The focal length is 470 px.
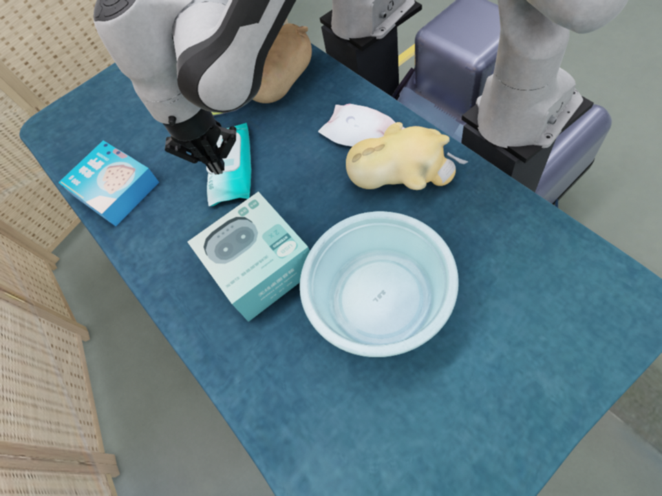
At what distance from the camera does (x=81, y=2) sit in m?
1.50

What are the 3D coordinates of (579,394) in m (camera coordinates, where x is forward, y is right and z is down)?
(0.729, 0.386, 0.227)

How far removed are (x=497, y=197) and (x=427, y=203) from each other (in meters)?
0.13

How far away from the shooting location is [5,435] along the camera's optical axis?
1121mm

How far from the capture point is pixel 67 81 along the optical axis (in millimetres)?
1609

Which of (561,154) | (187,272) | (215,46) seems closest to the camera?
(215,46)

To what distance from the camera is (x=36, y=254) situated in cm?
180.8

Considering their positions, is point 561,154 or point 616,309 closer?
point 616,309

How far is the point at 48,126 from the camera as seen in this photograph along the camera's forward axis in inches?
47.80

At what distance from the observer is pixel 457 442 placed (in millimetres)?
723

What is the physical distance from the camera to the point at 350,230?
0.84 m

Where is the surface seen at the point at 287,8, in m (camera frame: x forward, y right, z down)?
(0.523, -0.049, -0.268)

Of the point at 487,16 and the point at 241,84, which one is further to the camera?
the point at 487,16

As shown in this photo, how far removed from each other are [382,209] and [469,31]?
0.51m

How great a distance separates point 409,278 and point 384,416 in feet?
0.80

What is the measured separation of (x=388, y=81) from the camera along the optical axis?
1.34 metres

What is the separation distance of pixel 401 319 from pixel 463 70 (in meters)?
0.62
